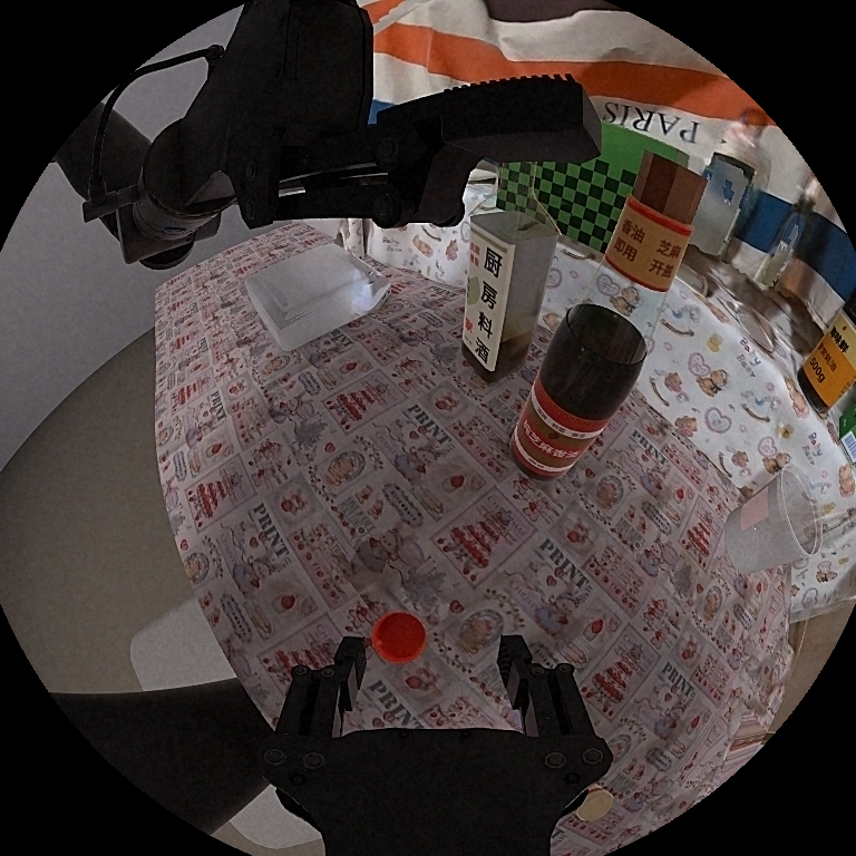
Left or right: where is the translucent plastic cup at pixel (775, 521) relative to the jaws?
right
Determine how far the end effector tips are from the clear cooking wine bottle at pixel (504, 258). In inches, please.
10.0 inches
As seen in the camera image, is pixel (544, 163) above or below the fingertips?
above
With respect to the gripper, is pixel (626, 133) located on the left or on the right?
right
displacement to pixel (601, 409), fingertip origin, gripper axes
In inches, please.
4.1 inches right, then 4.2 inches up, then 2.5 inches forward
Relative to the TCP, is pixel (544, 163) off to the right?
yes
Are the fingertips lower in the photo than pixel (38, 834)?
no
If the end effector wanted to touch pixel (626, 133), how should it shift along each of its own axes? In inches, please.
6.5 inches right, then 13.5 inches up, then 1.2 inches forward
